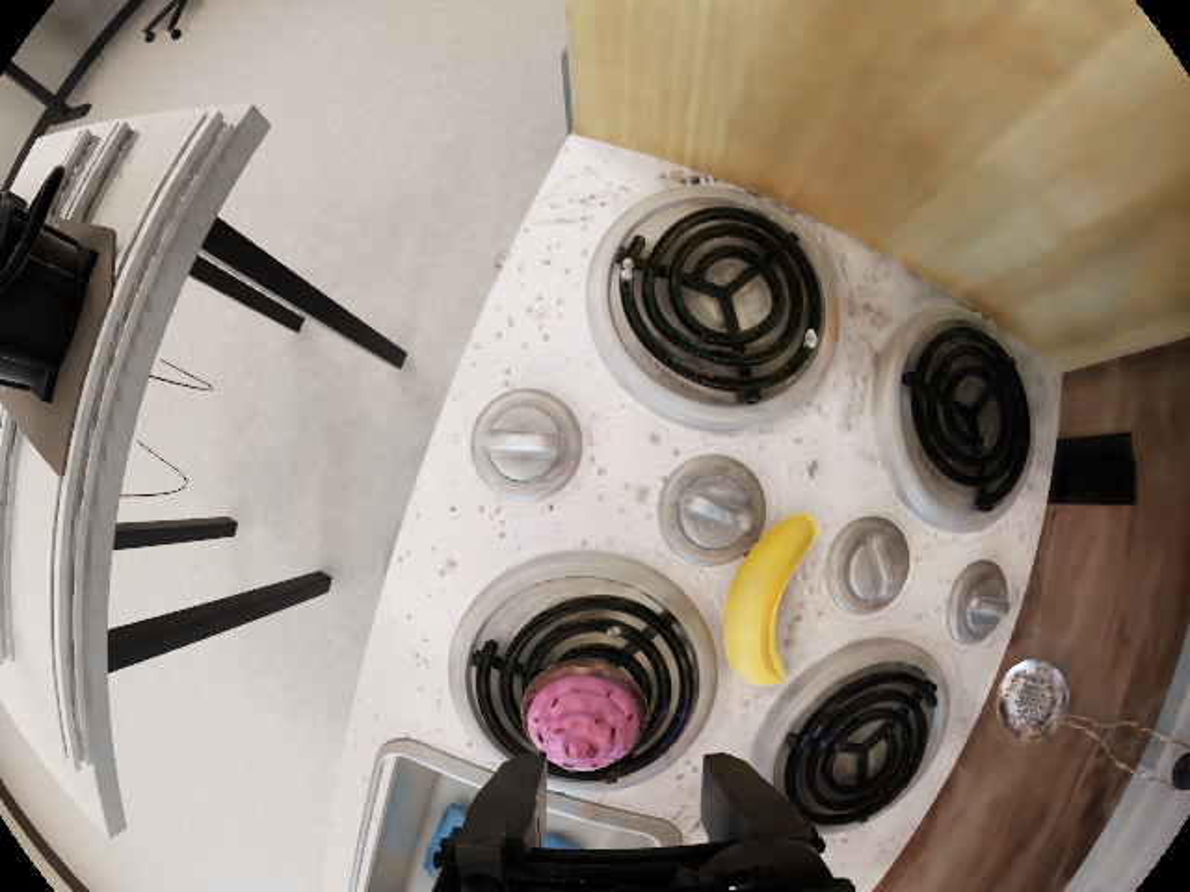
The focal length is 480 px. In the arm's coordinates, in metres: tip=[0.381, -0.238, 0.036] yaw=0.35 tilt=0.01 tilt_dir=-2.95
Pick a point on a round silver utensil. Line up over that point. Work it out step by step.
Round silver utensil: pixel (1001, 707)
Where the gripper would land: (620, 741)
Error right in the image ≈ 0.236 m
Error up in the image ≈ -0.044 m (as if seen from straight overhead; perspective puts the point's pixel above the landing spot)
Image right, in the arm's axes = (cos(yaw), sin(yaw)) = (cos(0.35), sin(0.35)) = (0.939, 0.343)
Image up, in the arm's axes = (-sin(yaw), cos(yaw)) = (-0.343, 0.939)
Move = error right × image right + error up × image up = 0.236 × (0.939, 0.343) + (-0.044) × (-0.343, 0.939) = (0.237, 0.040) m
Goal = tip + move = (0.381, -0.238) + (0.237, 0.040) = (0.618, -0.198) m
Distance to move = √(0.237² + 0.040²) = 0.240 m
Lined up before moving (within 0.02 m)? 0.240 ≥ 0.02, so no
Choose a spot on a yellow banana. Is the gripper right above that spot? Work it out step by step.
Yellow banana: pixel (755, 575)
Where the gripper would land: (620, 741)
Error right in the image ≈ 0.062 m
Error up in the image ≈ 0.058 m
Image right, in the arm's axes = (cos(yaw), sin(yaw)) = (cos(0.35), sin(0.35)) = (0.939, 0.343)
Image up, in the arm's axes = (-sin(yaw), cos(yaw)) = (-0.343, 0.939)
Move = error right × image right + error up × image up = 0.062 × (0.939, 0.343) + 0.058 × (-0.343, 0.939) = (0.038, 0.076) m
Goal = tip + move = (0.381, -0.238) + (0.038, 0.076) = (0.419, -0.162) m
Distance to move = √(0.038² + 0.076²) = 0.085 m
Lined up (within 0.02 m)? 0.085 ≥ 0.02, so no
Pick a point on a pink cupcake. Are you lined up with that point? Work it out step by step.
Pink cupcake: pixel (597, 725)
Where the gripper would land: (620, 741)
Error right in the image ≈ -0.009 m
Error up in the image ≈ 0.011 m
Image right, in the arm's axes = (cos(yaw), sin(yaw)) = (cos(0.35), sin(0.35)) = (0.939, 0.343)
Image up, in the arm's axes = (-sin(yaw), cos(yaw)) = (-0.343, 0.939)
Move = error right × image right + error up × image up = -0.009 × (0.939, 0.343) + 0.011 × (-0.343, 0.939) = (-0.012, 0.007) m
Goal = tip + move = (0.381, -0.238) + (-0.012, 0.007) = (0.369, -0.231) m
Distance to move = √((-0.012)² + 0.007²) = 0.014 m
Lined up (within 0.02 m)? 0.014 < 0.02, so yes
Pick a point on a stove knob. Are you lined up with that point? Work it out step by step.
Stove knob: pixel (867, 565)
Where the gripper would land: (620, 741)
Error right in the image ≈ 0.129 m
Error up in the image ≈ 0.055 m
Image right, in the arm's axes = (cos(yaw), sin(yaw)) = (cos(0.35), sin(0.35)) = (0.939, 0.343)
Image up, in the arm's axes = (-sin(yaw), cos(yaw)) = (-0.343, 0.939)
Move = error right × image right + error up × image up = 0.129 × (0.939, 0.343) + 0.055 × (-0.343, 0.939) = (0.102, 0.096) m
Goal = tip + move = (0.381, -0.238) + (0.102, 0.096) = (0.483, -0.142) m
Distance to move = √(0.102² + 0.096²) = 0.140 m
Lined up (within 0.02 m)? 0.140 ≥ 0.02, so no
